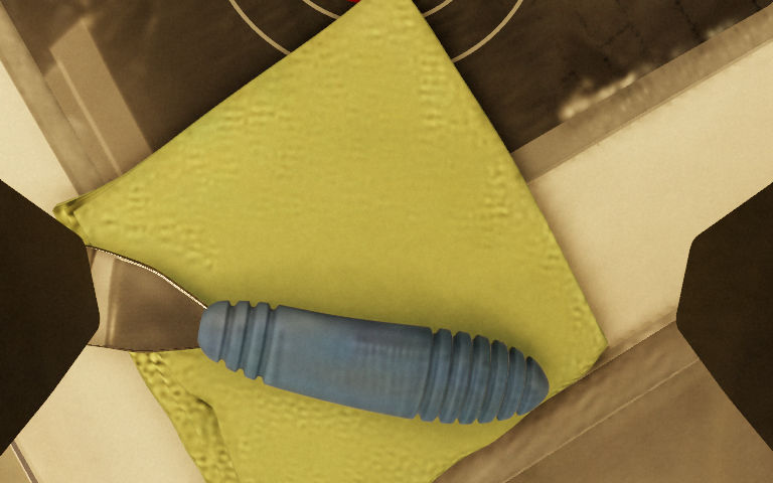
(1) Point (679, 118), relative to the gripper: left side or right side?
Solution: Right.
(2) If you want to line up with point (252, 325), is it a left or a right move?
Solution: Left.
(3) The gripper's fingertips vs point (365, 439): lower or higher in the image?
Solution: Higher.
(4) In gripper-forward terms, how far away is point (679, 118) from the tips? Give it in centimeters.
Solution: 11.0 centimeters.
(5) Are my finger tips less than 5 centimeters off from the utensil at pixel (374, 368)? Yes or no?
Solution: No.
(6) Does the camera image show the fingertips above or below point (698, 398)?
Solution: Above.
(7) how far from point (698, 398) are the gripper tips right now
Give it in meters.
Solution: 0.211 meters.
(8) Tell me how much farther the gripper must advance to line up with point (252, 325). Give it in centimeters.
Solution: 6.2 centimeters.
